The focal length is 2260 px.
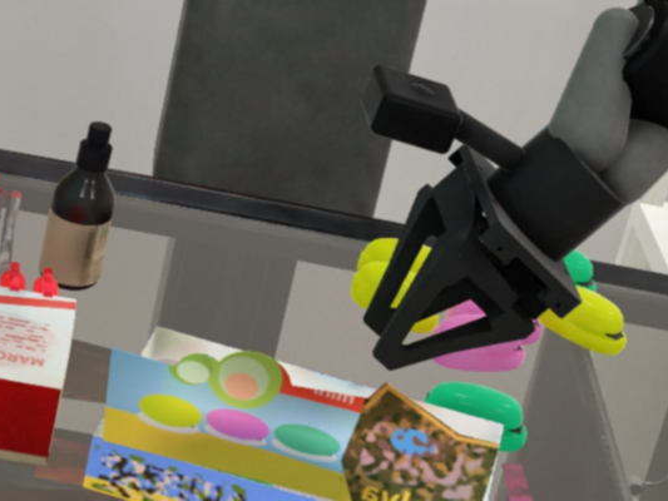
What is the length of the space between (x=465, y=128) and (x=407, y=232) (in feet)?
0.260

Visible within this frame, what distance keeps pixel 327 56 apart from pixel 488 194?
52.5 cm

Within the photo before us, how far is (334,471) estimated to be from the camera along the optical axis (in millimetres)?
1093

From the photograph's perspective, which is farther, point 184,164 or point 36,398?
point 184,164

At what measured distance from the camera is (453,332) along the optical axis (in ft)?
3.770

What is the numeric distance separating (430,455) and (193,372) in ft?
0.395

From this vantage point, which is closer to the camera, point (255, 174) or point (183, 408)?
point (183, 408)

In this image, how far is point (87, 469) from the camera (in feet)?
3.671

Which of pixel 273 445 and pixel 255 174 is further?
pixel 255 174

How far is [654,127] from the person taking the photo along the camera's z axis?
3.734ft

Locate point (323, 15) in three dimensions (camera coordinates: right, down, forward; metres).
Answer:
(-0.007, -0.168, 1.614)

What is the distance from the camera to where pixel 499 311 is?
113.0 centimetres

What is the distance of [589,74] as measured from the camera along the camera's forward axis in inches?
44.22

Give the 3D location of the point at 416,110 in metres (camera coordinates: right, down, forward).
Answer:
(0.040, -0.068, 1.092)

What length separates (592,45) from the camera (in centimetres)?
113.0

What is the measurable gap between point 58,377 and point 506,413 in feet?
0.854

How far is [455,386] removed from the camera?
1246mm
